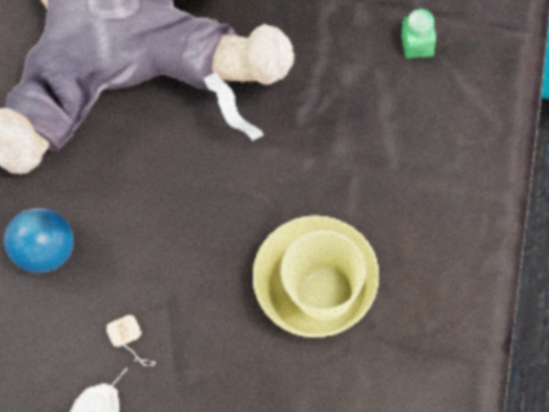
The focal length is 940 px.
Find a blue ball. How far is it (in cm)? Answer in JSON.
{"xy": [35, 237], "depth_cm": 87.5}
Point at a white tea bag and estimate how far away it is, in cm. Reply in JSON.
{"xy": [99, 408], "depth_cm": 88.6}
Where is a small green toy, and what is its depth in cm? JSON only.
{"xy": [416, 23], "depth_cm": 96.4}
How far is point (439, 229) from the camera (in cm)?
95.7
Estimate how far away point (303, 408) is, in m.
0.900
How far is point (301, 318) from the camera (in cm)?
92.1
